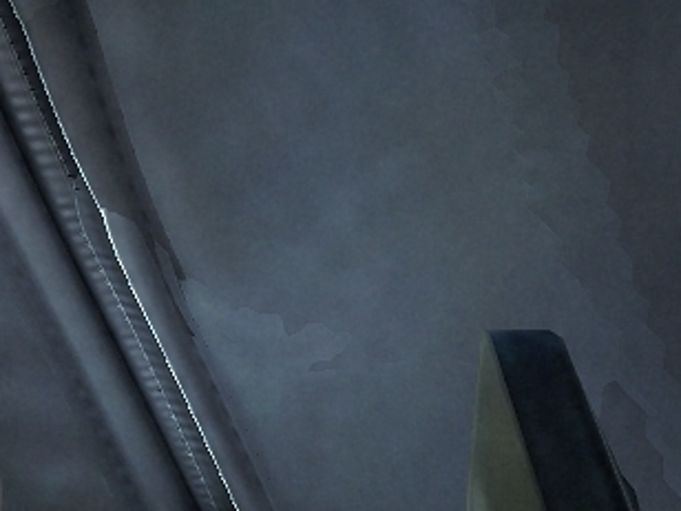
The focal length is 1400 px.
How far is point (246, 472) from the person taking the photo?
19.5cm

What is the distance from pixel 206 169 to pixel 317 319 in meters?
0.026

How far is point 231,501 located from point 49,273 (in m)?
0.044

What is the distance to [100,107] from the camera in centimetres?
17.0

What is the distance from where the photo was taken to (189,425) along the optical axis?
19.3 cm

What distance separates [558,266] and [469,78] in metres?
0.028

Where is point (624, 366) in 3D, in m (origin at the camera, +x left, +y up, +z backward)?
(-0.037, -0.014, -0.186)

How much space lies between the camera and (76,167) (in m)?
0.175

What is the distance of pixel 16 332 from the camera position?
185 mm

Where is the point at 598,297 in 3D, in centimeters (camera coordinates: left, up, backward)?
(-3.3, -0.5, -18.3)

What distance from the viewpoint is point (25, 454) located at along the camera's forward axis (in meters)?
0.191

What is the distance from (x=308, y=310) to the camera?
0.608 ft

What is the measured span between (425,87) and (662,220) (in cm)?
3.5

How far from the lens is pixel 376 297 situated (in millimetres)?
184

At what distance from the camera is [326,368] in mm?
190

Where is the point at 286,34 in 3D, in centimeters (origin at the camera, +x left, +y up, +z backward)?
(0.6, 2.7, -16.7)

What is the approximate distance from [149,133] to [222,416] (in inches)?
1.68
